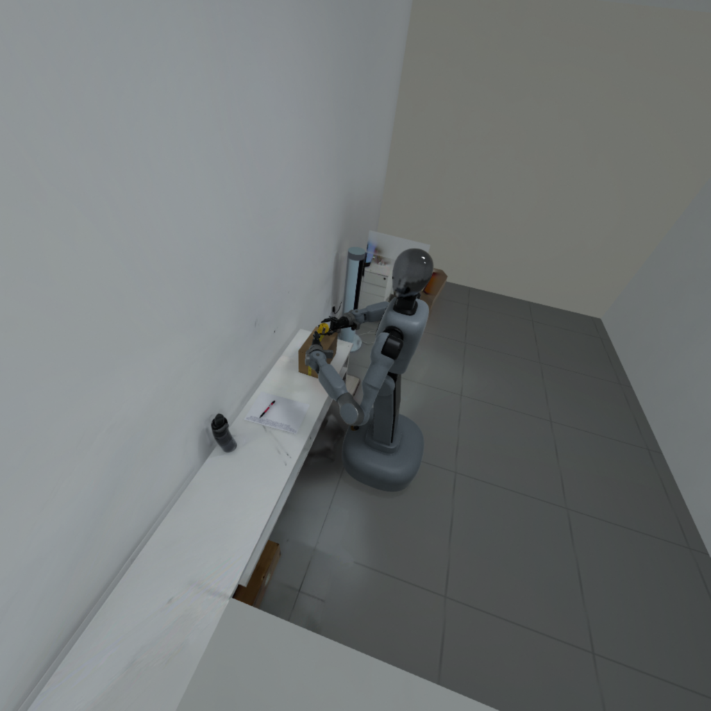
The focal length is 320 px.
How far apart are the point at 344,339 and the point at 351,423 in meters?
1.94

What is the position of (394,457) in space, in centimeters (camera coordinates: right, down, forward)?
(25.8, 68.7, 217.5)

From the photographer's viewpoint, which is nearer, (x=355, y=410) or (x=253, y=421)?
(x=355, y=410)

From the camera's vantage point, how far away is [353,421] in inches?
55.74

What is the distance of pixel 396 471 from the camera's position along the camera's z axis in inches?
83.41

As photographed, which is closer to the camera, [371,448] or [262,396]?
[262,396]

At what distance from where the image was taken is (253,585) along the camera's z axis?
1637mm

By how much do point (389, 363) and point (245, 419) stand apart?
86.6 centimetres

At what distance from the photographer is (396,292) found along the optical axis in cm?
147.4

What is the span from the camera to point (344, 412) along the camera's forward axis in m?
1.45

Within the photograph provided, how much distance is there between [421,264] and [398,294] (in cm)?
17.8

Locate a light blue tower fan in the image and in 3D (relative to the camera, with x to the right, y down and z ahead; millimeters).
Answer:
(353, 269), at (-14, -715, 2706)

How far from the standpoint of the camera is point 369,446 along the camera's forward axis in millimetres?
2208

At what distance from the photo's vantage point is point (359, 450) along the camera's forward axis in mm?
2193

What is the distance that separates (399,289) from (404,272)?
9.2cm

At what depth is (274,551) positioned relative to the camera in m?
1.76

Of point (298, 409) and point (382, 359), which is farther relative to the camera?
point (298, 409)

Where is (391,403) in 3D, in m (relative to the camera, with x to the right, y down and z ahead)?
(0.207, 0.280, 1.881)
